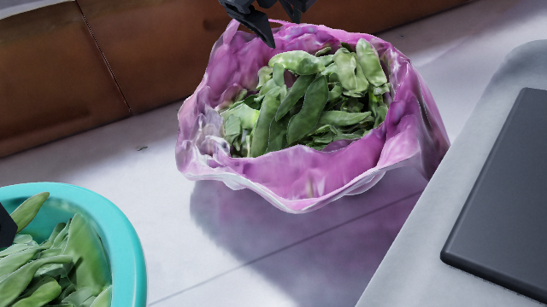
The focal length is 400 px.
By my estimate, the green pod at (297, 60) is 0.60 metres from the camera.
By my estimate, the point at (43, 194) is 0.32 metres from the camera.
By my estimate, the point at (33, 163) is 0.79 metres from the camera.
By my estimate, the point at (317, 144) is 0.55 metres from the camera.
